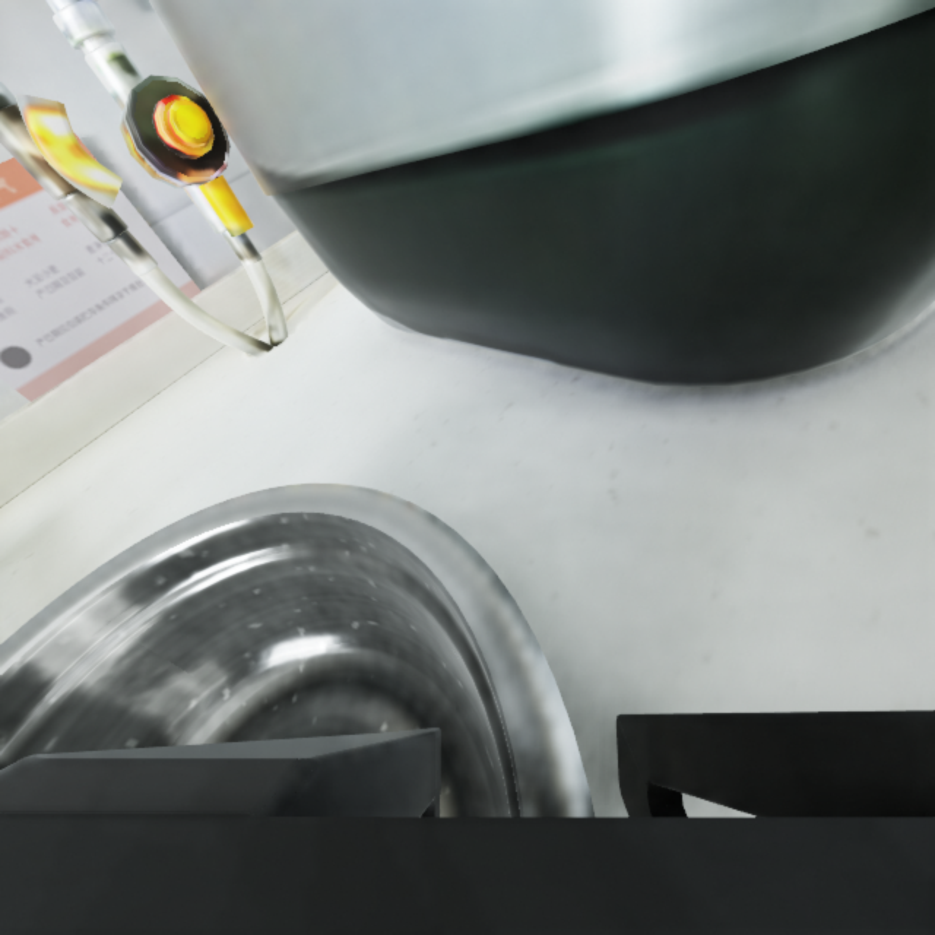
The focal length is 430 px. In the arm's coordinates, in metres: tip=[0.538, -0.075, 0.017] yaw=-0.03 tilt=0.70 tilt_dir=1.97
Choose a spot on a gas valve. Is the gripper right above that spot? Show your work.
Gas valve: at (171, 145)
Spot straight below the gripper: (559, 787)
Offset right in the picture ≈ -0.185 m
Offset up in the picture ≈ 0.345 m
Picture right, in the arm's axes = (cos(yaw), sin(yaw)) = (cos(-0.03), sin(-0.03)) = (1.000, -0.030)
Picture up, in the arm's axes = (-sin(yaw), cos(yaw)) = (0.030, 1.000)
Move = offset right * picture right + offset up * picture up = -0.185 * (1.000, -0.030) + 0.345 * (0.030, 1.000) = (-0.175, 0.351) m
New position = tip + move = (0.538, -0.075) + (-0.175, 0.351) = (0.363, 0.276) m
Distance to move = sqrt((-0.175)^2 + 0.351^2) = 0.392 m
Lined up (within 0.02 m)? 0.392 >= 0.02, so no
